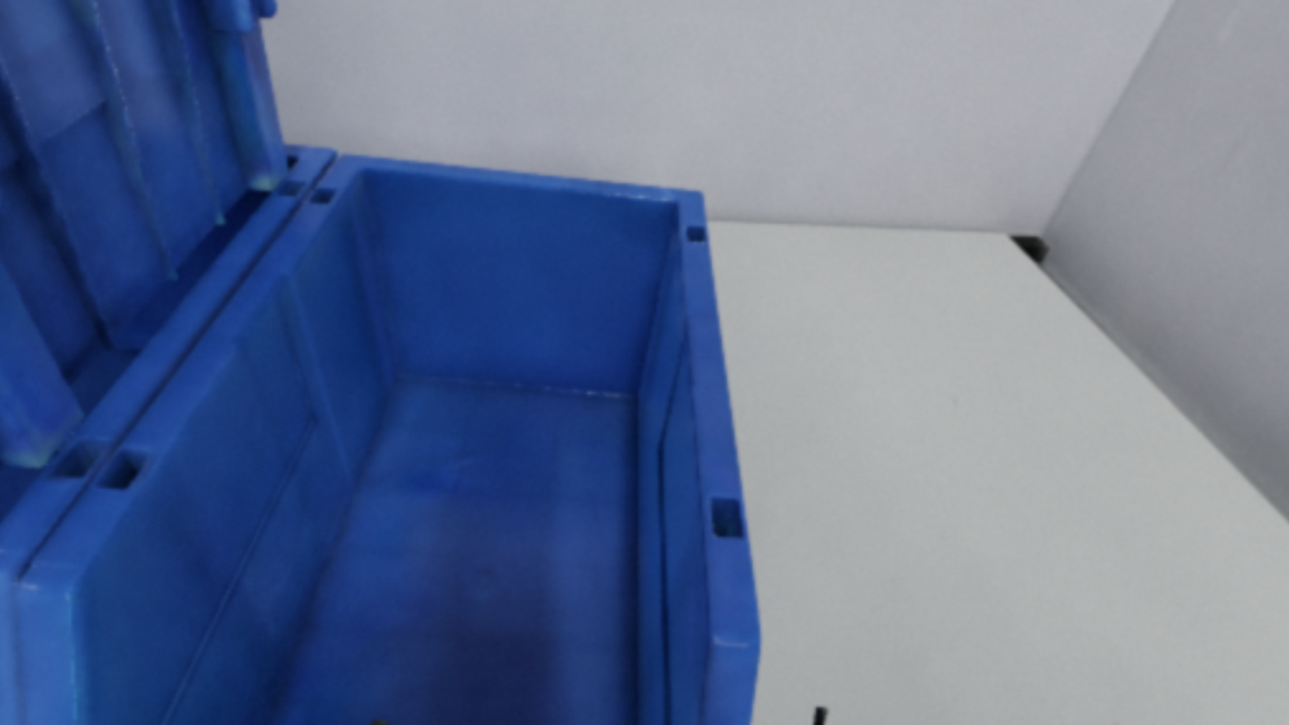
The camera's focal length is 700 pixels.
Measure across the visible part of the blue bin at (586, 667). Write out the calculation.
True span ≈ 15.1 cm
Opposite edges: (63, 516), (752, 571)
Apparent span = √((752 − 63)² + (571 − 516)²) = 691 px
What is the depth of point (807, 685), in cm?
25.9
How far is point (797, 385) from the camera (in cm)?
38.7
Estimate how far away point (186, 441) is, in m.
0.175
